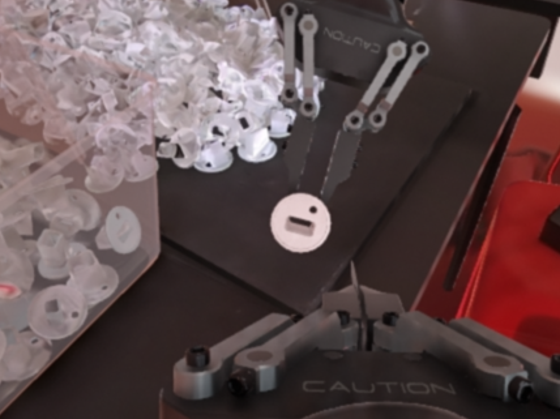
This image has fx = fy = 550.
[request] How far does the spot at x=367, y=403 lie from the point of view of this shot?
[reply] 91mm
[request] Is the spot at x=248, y=165 or the white plastic flanged disc at x=299, y=243 the nearer one?
[reply] The white plastic flanged disc at x=299, y=243
[request] how far between the spot at x=367, y=403 and the white plastic flanged disc at x=299, y=243
[reply] 225mm
[request] how much further back is the spot at x=518, y=264 compared to the spot at x=398, y=383
[reply] 626mm
[request] What distance separates the spot at x=521, y=393 from the camera?
[reply] 112mm
